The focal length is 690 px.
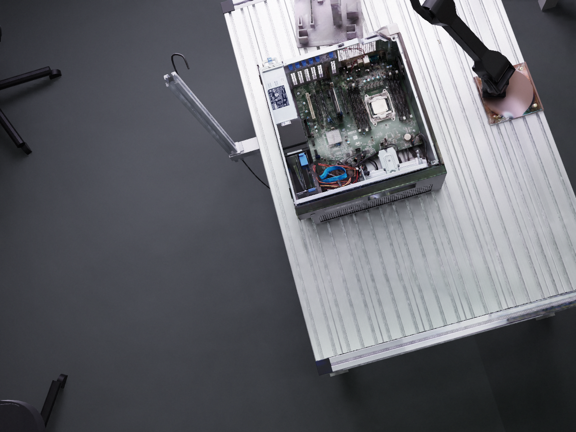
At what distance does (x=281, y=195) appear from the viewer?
2052 mm

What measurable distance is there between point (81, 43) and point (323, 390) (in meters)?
1.895

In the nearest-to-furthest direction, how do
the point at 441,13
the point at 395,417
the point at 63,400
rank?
1. the point at 441,13
2. the point at 395,417
3. the point at 63,400

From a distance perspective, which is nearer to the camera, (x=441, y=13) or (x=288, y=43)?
(x=441, y=13)

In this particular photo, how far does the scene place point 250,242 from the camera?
285.8 centimetres

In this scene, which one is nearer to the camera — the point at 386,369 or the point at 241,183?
the point at 386,369

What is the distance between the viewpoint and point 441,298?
1930 mm

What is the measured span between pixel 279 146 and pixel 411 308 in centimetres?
59.0

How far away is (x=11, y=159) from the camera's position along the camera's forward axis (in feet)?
10.096

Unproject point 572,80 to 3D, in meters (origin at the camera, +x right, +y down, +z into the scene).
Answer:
(1.174, -0.559, 2.834)

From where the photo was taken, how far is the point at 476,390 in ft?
8.607

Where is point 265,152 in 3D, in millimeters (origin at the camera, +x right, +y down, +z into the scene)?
(-68, -192, 2088)

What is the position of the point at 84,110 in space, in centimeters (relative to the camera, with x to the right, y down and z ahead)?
(-91.3, -47.2, 308.3)

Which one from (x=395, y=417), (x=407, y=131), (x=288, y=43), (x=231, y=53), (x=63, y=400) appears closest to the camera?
(x=407, y=131)

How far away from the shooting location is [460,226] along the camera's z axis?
196.7cm

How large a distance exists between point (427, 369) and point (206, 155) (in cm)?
127.6

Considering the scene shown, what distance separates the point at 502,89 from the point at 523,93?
0.286 ft

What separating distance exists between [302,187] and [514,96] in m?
0.680

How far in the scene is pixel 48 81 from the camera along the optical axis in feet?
10.293

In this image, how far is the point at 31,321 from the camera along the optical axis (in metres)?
2.904

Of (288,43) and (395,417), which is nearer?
(288,43)

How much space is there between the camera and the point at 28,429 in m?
2.344

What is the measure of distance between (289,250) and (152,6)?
168.0 centimetres
